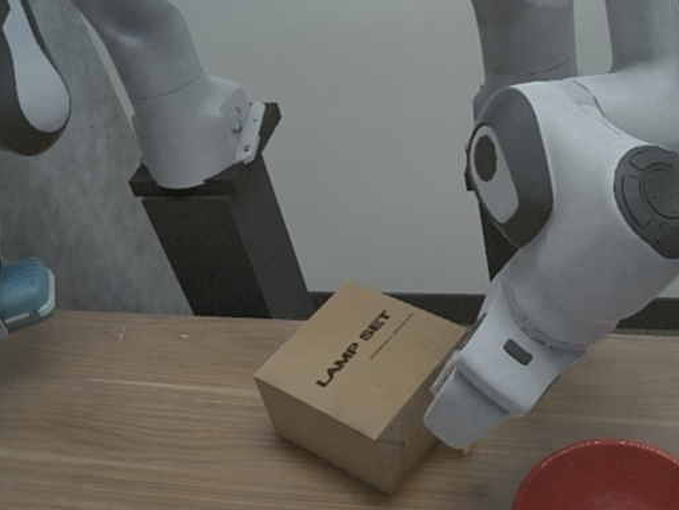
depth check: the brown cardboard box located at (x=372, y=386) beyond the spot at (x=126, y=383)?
no

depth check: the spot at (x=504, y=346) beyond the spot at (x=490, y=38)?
no

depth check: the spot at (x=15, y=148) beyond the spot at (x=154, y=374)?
no

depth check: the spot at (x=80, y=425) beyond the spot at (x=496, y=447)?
yes

